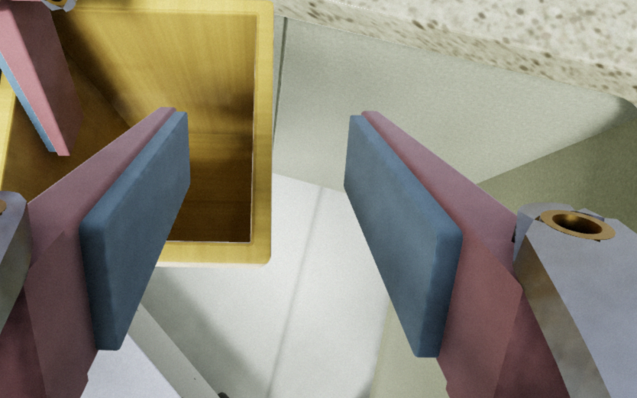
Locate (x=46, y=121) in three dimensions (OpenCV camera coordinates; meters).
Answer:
(-0.090, -0.025, 0.131)

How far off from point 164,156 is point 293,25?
0.39 metres

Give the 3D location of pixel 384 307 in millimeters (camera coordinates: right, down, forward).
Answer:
(159, 270, 1153)

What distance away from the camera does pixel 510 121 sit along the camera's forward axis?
21.13 inches

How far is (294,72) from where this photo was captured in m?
0.53

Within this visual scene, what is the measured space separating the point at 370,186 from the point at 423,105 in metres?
0.48

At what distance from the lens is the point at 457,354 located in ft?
0.19

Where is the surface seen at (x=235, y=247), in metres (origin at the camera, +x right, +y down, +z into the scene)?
(-0.024, 0.014, 0.125)

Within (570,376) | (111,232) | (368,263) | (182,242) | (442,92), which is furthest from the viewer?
(368,263)

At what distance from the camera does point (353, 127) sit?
0.340 ft

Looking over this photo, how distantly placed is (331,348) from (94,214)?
1.13 m

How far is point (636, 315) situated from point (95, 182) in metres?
0.06

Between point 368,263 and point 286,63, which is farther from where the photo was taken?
point 368,263

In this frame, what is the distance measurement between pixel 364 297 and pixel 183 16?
1.07 meters

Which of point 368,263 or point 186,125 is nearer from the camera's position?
point 186,125

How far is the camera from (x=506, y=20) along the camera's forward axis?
1.225 ft

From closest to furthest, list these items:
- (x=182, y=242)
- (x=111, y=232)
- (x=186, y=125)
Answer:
(x=111, y=232)
(x=186, y=125)
(x=182, y=242)

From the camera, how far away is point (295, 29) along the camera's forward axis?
1.435 feet

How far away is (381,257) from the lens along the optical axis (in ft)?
0.26

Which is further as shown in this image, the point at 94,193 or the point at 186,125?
the point at 186,125

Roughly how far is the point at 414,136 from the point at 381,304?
2.034 ft

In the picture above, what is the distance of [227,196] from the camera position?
0.26 m

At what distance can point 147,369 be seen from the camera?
2.284 feet
